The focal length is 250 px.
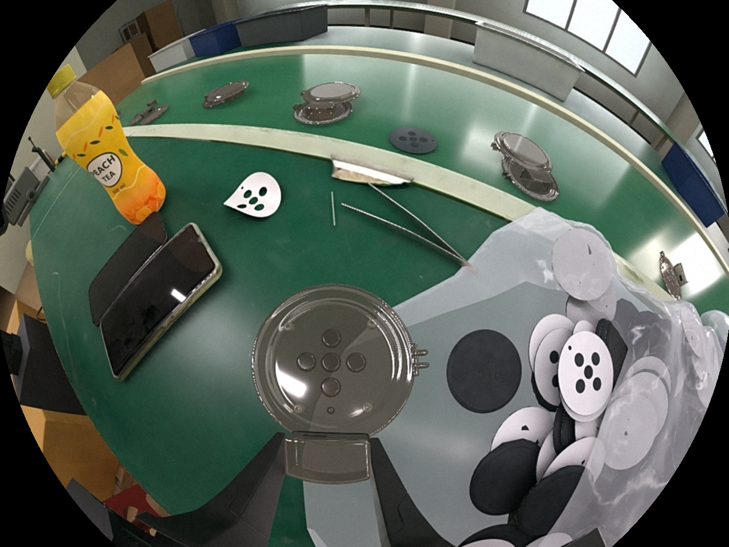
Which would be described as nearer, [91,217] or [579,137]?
[91,217]

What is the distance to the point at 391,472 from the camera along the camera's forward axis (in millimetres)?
78

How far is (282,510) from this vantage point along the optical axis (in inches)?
4.67

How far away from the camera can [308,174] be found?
0.251 m

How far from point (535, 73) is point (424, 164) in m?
0.555

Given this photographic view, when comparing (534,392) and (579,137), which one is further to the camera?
(579,137)

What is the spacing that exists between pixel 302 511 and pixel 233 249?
0.223 meters

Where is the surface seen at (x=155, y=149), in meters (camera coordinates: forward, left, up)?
(0.308, 0.376, 0.223)

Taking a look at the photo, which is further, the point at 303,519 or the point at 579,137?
the point at 579,137

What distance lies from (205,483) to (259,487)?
129 millimetres

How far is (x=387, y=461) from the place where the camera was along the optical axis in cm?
8.4

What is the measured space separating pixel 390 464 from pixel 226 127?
43.2 centimetres

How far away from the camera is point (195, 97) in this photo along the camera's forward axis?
42.8cm

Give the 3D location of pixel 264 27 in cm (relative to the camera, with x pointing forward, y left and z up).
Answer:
(51.0, 33.1, 81.6)

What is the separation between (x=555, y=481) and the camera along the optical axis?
93 millimetres

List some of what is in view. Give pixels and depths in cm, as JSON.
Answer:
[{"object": "round plastic housing", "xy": [351, 382], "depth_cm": 12.8}, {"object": "white perforated disc", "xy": [589, 379], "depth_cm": 12.1}, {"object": "black phone", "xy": [123, 333], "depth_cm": 16.1}, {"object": "parts bin", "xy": [503, 48], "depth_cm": 38.5}, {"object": "elongated strip", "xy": [345, 165], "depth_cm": 24.7}]

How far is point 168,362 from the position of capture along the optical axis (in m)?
0.164

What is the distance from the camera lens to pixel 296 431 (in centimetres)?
11.2
